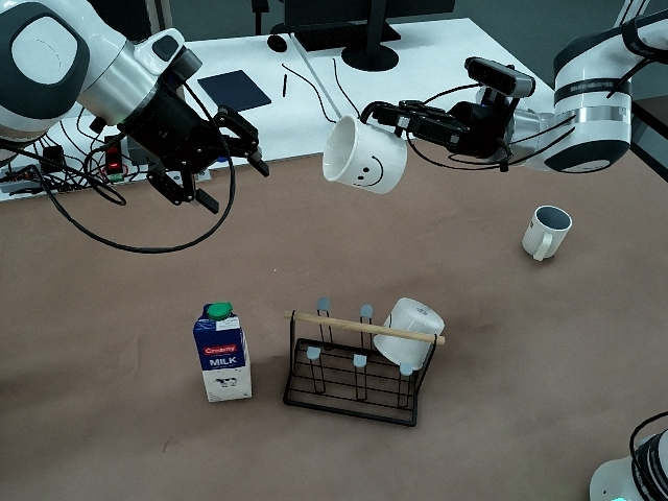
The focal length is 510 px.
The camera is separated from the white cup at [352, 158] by 25.8 inches.
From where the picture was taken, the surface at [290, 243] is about 44.7 inches away.
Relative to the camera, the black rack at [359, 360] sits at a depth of 30.4 inches.
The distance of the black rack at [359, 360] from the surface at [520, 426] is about 13.1 inches.
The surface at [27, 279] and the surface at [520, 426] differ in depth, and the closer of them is the surface at [520, 426].
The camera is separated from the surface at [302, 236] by 45.4 inches.
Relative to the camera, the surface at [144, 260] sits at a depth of 42.3 inches.
